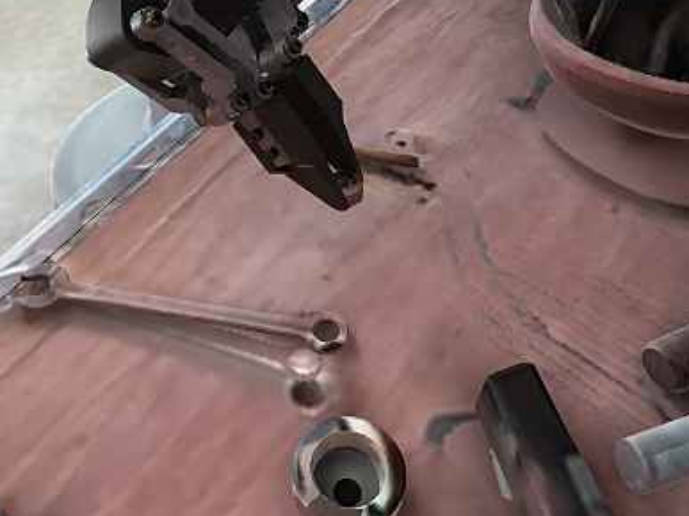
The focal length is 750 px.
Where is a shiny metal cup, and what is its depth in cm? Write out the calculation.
Location: (305, 465)
Edge pixels: (291, 476), (405, 476)
Apparent span = 405 - 291 = 114 px
True span ≈ 3.7 cm
Distance from the camera = focal length * true span / apparent span = 750 * 3.7 / 114 = 24.3 cm
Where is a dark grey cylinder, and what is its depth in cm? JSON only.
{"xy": [677, 365], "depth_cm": 27.3}
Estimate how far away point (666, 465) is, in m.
0.248
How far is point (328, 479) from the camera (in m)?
0.268
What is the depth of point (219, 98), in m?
0.267
